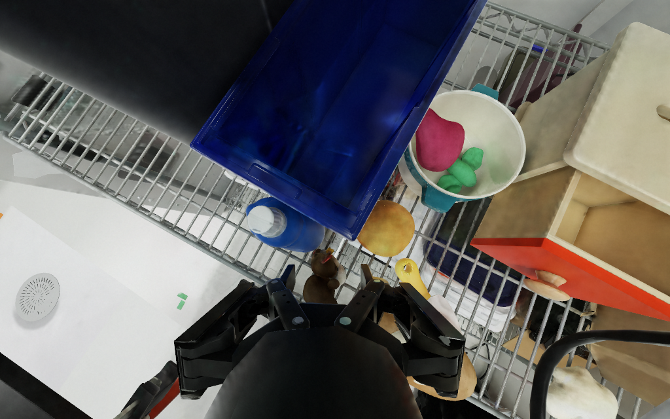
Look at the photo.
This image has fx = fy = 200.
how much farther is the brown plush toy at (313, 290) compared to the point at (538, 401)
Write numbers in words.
one hundred nineteen millimetres
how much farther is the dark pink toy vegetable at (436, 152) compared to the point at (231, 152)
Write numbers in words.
eighty-two millimetres
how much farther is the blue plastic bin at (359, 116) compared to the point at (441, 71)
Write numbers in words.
one hundred thirty-eight millimetres
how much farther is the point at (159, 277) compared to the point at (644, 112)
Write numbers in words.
eight hundred nine millimetres
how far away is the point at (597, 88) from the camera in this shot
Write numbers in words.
one hundred sixty-nine millimetres
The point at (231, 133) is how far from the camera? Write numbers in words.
one hundred fifty-five millimetres
